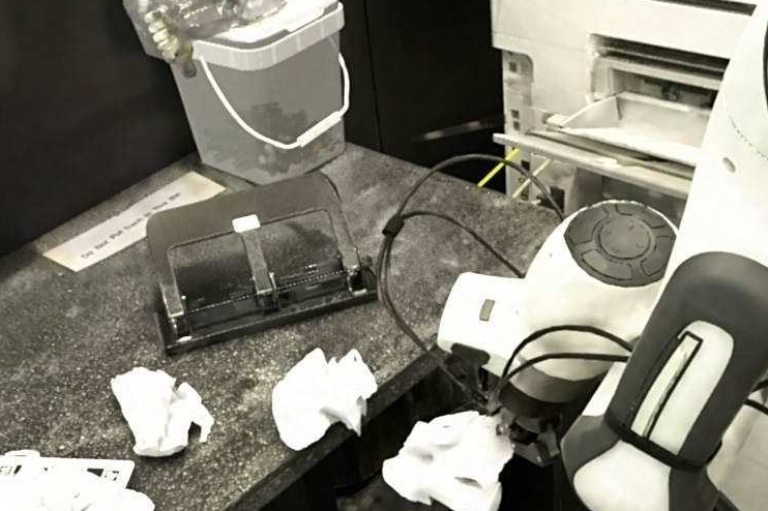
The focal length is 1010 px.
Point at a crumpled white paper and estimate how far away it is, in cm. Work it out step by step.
Location: (440, 453)
Opposite edges: (404, 443), (501, 470)
Size in the image = √((501 - 404)² + (470 - 443)²) = 101 px
Real size ≈ 9.3 cm
Depth = focal length × real size / size in the image = 1010 × 9.3 / 101 = 93.0 cm
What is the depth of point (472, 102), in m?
2.065
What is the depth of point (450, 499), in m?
0.923
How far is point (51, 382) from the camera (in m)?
1.194
